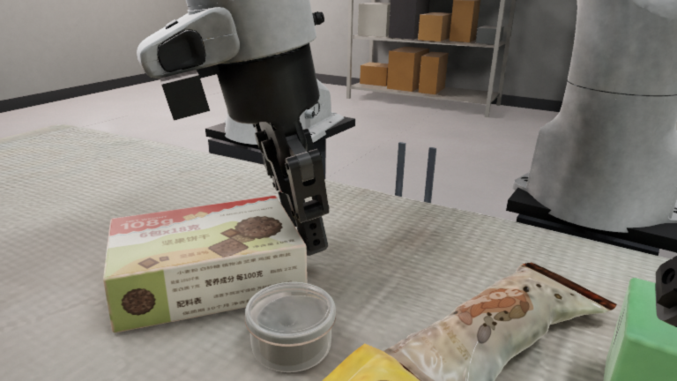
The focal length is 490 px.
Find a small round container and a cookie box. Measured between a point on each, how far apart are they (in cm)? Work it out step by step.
Small round container: pixel (263, 354), depth ≈ 32.6 cm
Cookie box: pixel (237, 259), depth ≈ 37.3 cm
Difference in the image plane ≈ 6.2 cm
Depth difference = 37.3 - 32.6 = 4.7 cm
Straight-line distance = √(difference in the image plane² + depth difference²) = √(6.2² + 4.7²) = 7.8 cm
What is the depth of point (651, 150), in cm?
49.2
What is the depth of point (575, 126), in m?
0.519
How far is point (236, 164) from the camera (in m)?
0.697
